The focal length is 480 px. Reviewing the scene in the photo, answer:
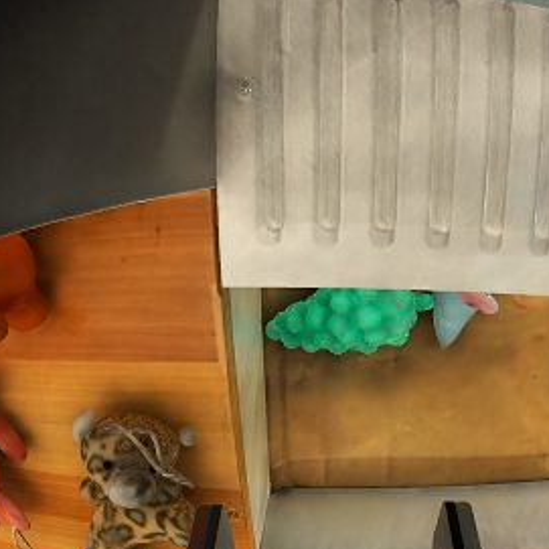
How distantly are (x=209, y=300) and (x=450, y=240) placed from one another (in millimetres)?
83

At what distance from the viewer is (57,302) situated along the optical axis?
171mm

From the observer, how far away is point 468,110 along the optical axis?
136mm

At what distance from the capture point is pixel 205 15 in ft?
0.412

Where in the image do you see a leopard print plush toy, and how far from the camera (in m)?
[140,483], 0.150 m

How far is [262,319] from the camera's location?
25.3cm

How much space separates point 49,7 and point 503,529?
11.34 inches

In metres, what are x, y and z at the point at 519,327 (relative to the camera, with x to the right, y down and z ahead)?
(0.141, 0.027, 0.248)

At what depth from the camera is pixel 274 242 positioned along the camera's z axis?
0.156m

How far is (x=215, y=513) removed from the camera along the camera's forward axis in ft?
0.333

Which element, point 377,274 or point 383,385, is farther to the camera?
point 383,385

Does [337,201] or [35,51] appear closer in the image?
[35,51]

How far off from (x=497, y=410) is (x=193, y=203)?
0.213 m

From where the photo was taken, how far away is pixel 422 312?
10.04 inches

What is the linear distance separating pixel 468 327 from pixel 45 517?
0.839ft

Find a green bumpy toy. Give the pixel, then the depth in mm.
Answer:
(349, 325), 227 mm

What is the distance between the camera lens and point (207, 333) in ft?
0.546

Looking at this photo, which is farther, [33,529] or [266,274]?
[33,529]

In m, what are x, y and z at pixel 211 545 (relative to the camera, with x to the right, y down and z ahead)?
(-0.015, 0.059, 0.093)
